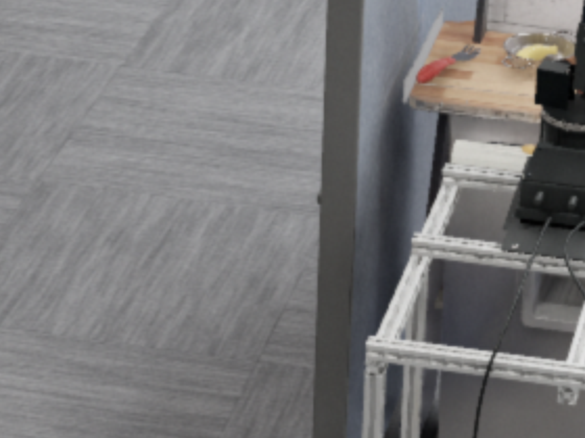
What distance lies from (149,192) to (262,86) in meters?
0.48

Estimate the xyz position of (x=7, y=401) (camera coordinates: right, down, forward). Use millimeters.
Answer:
(-411, 264, 4096)

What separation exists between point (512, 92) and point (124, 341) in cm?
88.9

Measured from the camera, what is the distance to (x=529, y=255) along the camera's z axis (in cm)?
323.2

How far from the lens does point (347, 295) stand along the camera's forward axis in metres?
3.59

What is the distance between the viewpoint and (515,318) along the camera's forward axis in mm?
3747

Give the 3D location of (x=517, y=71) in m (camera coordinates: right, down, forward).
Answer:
(0.294, -0.193, 3.708)

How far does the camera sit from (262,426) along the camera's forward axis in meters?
4.05

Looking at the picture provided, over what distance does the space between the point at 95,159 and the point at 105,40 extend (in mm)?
516

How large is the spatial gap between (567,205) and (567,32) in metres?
0.55

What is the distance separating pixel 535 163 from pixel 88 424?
100.3 cm

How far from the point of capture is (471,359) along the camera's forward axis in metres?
3.01

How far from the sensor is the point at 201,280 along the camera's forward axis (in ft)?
14.59

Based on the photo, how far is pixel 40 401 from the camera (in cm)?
409.8

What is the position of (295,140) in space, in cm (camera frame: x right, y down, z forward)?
(0.6, -13.6, 492.0)

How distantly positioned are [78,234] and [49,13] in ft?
3.05

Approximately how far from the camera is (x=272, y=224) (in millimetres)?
4629

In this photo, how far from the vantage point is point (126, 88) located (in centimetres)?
509.9
